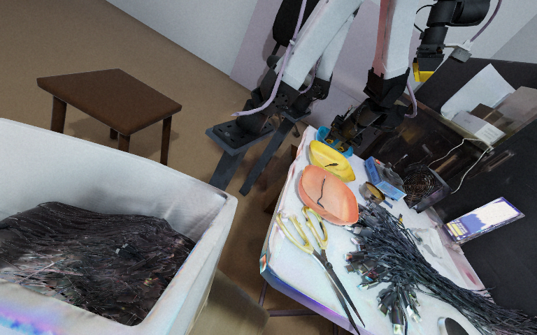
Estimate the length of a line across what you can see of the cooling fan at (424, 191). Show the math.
Physical size ≈ 12.4 cm
Edge pixels: (410, 173), (434, 204)
Size in pixels = √((434 − 410)² + (204 − 173)²) = 39 px
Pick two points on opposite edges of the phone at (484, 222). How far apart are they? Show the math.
Physical size ≈ 7.6 cm
Edge pixels: (478, 207), (489, 231)
Size in pixels = √((489 − 478)² + (231 − 207)²) = 26 px
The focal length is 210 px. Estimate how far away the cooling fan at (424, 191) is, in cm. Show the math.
Distance = focal length × physical size ÷ size in pixels = 210 × 12.4 ÷ 39 = 66.8 cm
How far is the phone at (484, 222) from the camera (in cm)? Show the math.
Distance = focal length × physical size ÷ size in pixels = 210 × 7.6 ÷ 26 = 61.4 cm
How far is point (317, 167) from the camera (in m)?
0.498
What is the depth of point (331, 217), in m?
0.389
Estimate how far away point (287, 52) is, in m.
0.400
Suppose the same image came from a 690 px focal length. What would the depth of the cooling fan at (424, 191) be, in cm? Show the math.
Distance = focal length × physical size ÷ size in pixels = 690 × 12.4 ÷ 39 = 219.4 cm
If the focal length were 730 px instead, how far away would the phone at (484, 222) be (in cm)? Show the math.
Distance = focal length × physical size ÷ size in pixels = 730 × 7.6 ÷ 26 = 213.4 cm
